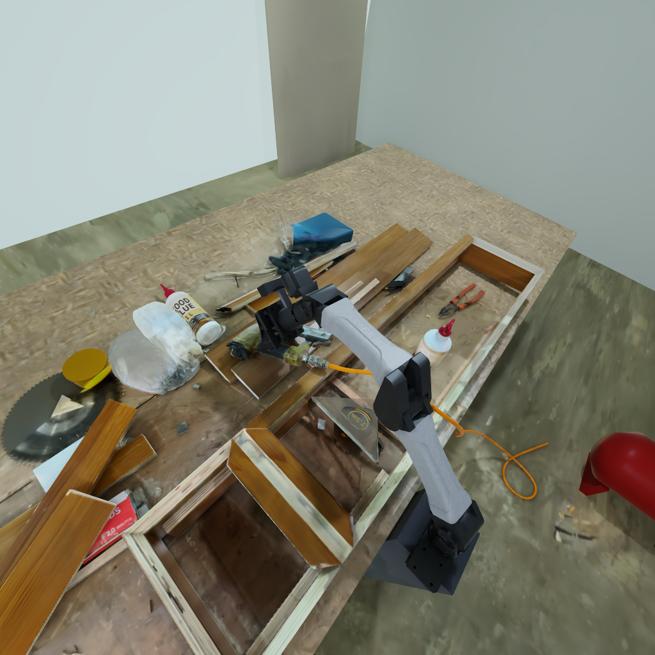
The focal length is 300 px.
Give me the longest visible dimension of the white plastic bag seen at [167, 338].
About 185 mm.
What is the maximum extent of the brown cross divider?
About 301 mm.
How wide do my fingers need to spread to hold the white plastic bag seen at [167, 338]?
About 99 mm.
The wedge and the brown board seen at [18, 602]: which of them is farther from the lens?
The wedge.
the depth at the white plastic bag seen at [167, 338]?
About 716 mm.
